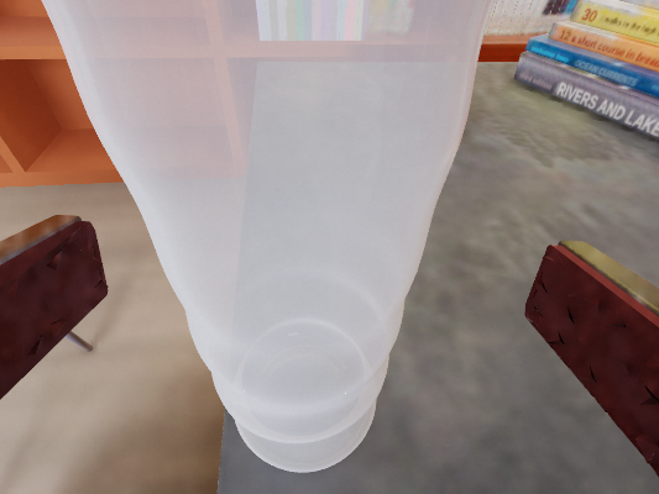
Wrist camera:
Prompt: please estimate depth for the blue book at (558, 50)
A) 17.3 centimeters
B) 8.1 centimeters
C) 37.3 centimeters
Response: C) 37.3 centimeters

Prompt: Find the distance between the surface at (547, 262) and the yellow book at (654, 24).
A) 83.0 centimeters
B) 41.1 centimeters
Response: B) 41.1 centimeters

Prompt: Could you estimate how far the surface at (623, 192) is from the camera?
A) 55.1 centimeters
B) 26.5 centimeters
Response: B) 26.5 centimeters

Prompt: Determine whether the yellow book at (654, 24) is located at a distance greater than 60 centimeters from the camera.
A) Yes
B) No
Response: B) No

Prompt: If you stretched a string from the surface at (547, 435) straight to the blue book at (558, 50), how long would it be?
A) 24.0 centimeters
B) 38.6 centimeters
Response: B) 38.6 centimeters

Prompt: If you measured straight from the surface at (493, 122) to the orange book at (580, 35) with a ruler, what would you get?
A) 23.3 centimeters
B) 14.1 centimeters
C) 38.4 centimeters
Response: B) 14.1 centimeters

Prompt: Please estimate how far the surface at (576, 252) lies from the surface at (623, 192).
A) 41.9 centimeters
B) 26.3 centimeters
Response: B) 26.3 centimeters

